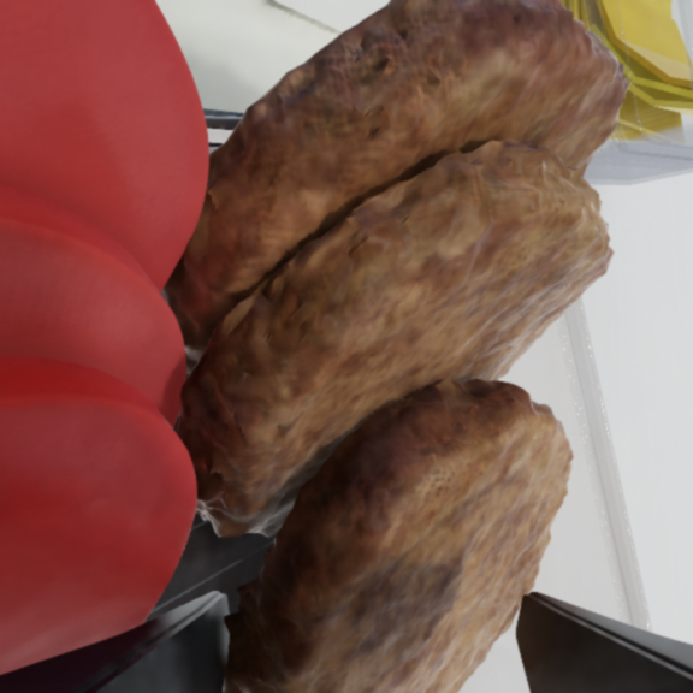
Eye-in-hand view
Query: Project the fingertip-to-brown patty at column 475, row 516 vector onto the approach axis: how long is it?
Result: 0.008 m
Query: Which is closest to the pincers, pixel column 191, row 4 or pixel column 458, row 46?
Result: Pixel column 458, row 46
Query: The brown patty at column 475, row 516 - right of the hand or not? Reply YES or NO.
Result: YES
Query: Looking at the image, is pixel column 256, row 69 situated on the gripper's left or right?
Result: Left
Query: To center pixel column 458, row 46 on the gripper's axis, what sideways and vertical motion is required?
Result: Right: 0.008 m and up: 0.094 m
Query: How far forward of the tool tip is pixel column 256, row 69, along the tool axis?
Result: 0.090 m
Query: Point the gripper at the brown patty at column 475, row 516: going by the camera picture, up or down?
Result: Up
